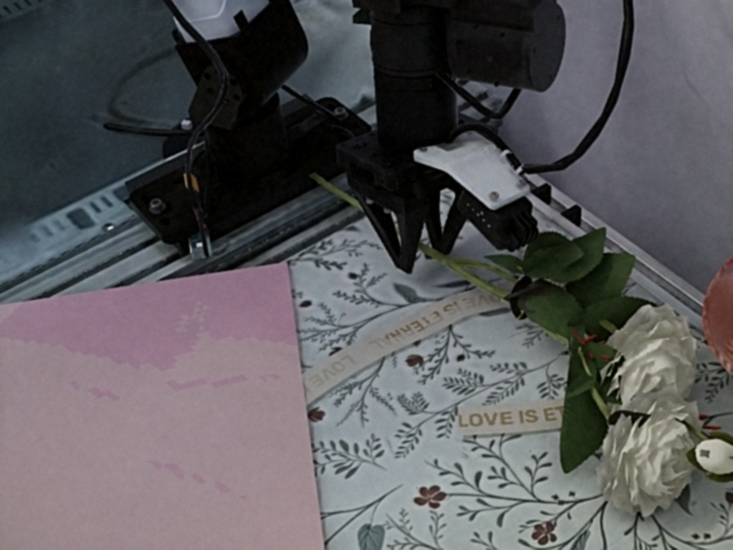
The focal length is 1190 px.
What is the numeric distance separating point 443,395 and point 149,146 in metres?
0.384

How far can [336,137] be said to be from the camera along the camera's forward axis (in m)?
0.994

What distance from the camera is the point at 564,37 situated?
780 mm

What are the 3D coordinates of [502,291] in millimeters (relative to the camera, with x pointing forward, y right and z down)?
(846, 97, 12)

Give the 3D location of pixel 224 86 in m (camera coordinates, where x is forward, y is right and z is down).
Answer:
(0.775, -0.092, -0.123)

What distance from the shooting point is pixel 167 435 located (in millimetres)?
811

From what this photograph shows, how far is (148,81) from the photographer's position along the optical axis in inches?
44.14

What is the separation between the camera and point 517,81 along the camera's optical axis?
2.479ft

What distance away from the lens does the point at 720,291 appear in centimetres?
80.1

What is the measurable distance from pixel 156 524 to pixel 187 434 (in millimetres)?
72

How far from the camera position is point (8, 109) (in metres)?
1.111

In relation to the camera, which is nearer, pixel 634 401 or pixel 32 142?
pixel 634 401

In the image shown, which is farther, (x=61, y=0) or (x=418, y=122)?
(x=61, y=0)

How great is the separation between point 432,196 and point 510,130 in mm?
203

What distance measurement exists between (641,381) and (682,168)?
8.07 inches

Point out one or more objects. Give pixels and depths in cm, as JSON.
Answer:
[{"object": "white peony spray", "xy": [660, 439], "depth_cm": 71.7}, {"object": "cream ribbon", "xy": [483, 302], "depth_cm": 87.6}]

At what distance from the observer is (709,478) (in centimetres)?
68.8
